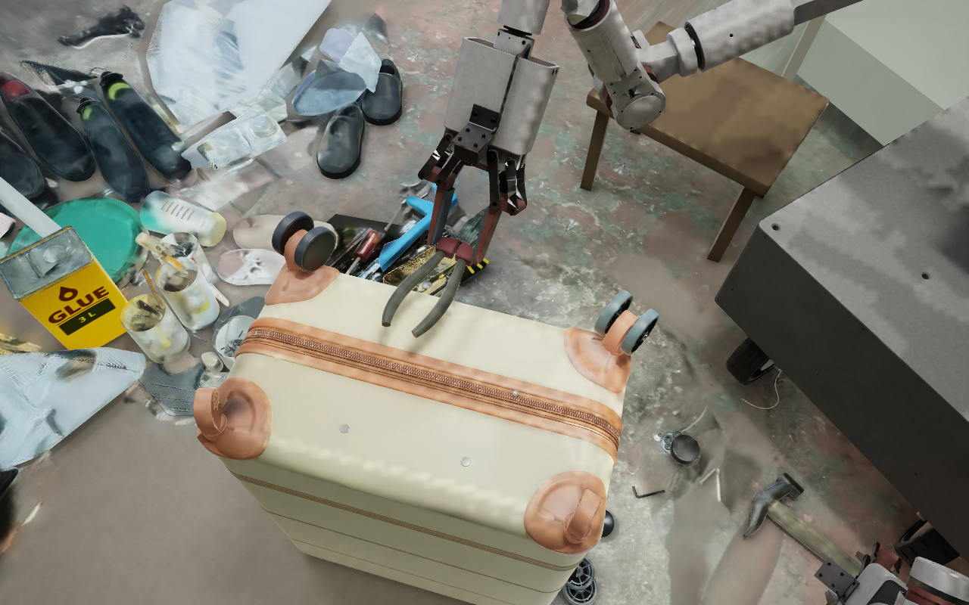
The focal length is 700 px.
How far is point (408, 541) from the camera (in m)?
0.774
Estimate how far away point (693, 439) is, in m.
1.174
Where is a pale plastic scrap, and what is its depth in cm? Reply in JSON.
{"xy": [359, 62], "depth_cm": 152.8}
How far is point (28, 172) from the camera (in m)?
1.411
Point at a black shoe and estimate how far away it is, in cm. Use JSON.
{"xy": [385, 100], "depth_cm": 154.2}
